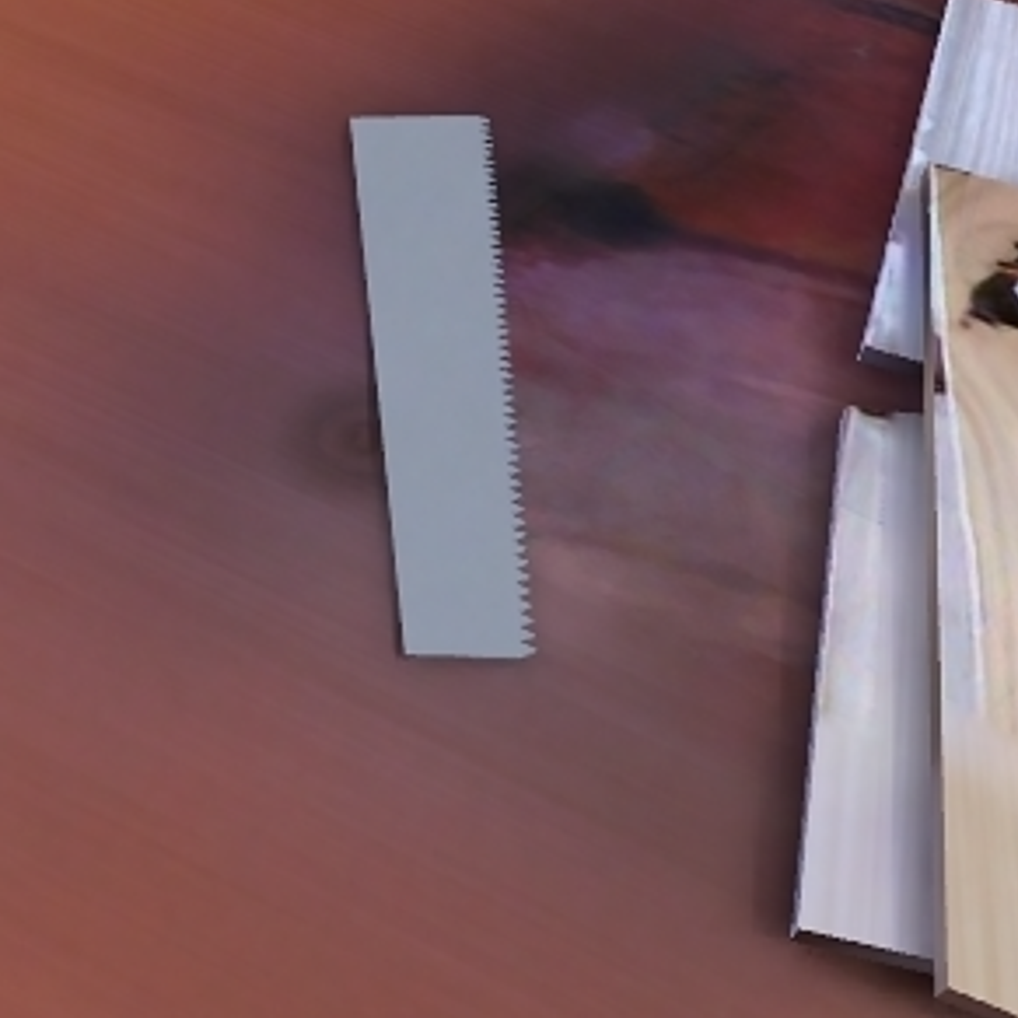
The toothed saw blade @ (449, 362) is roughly 0.03 m across.
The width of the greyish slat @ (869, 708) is 0.03 m.
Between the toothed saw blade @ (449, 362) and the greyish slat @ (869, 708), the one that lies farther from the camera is the toothed saw blade.
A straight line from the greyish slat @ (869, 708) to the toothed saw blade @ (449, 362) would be 0.15 m long.
